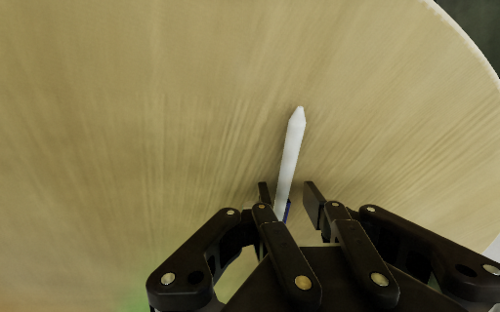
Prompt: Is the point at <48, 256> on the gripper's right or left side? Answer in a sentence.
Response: To bring the tool in line with the point at <48, 256>, nudge it left.

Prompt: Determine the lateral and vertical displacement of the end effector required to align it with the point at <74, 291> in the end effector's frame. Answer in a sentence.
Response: The in-plane displacement from the gripper axis to the point at <74, 291> amounts to 0.312 m to the left and 0.228 m down.

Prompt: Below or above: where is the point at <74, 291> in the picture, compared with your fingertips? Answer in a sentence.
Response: The point at <74, 291> appears below the fingertips in the picture.

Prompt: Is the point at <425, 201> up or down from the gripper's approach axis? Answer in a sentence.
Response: In the gripper frame, the vertical direction toward the point at <425, 201> is down.

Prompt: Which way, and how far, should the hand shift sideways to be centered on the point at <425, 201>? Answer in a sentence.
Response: The left/right displacement of the point at <425, 201> relative to the tool tip is 0.135 m to the right.

